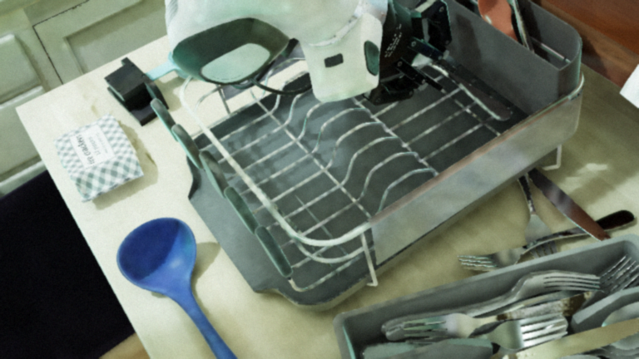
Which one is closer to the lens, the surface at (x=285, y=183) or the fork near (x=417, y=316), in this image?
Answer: Of the surface at (x=285, y=183) and the fork near (x=417, y=316), the lower depth value goes to the fork near (x=417, y=316).
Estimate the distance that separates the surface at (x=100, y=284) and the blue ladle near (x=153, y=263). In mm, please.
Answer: The distance from the surface at (x=100, y=284) to the blue ladle near (x=153, y=263) is 1022 mm.
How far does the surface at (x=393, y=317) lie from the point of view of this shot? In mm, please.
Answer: In this image, the depth of the surface at (x=393, y=317) is roughly 741 mm.
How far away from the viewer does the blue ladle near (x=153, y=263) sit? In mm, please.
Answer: The camera sees the blue ladle near (x=153, y=263) at a depth of 847 mm.
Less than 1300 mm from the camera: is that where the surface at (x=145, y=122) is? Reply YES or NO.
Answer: YES.
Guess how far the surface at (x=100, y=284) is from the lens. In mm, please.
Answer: Seen from the camera, the surface at (x=100, y=284) lies at a depth of 1801 mm.
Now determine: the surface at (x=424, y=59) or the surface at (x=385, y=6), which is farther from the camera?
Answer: For the surface at (x=424, y=59) versus the surface at (x=385, y=6), the deeper object is the surface at (x=424, y=59).
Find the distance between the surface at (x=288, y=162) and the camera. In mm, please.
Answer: The distance between the camera and the surface at (x=288, y=162) comes out to 914 mm.
